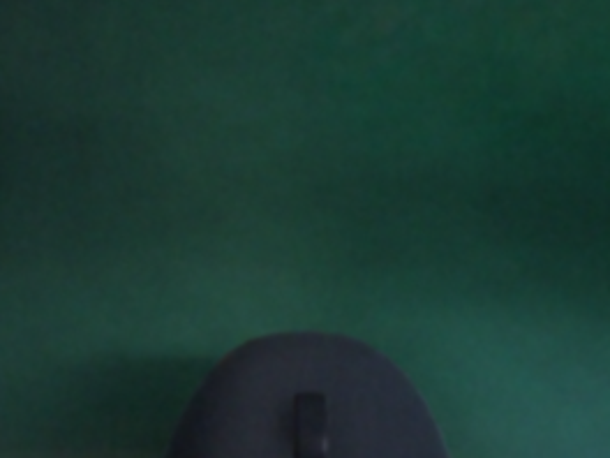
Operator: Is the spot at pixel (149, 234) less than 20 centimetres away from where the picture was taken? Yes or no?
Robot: No
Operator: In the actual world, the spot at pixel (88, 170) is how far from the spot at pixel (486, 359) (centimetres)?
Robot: 10.0 centimetres
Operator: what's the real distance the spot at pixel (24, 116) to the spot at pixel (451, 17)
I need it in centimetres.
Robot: 10.4 centimetres
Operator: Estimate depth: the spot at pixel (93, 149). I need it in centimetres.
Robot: 28.1 centimetres
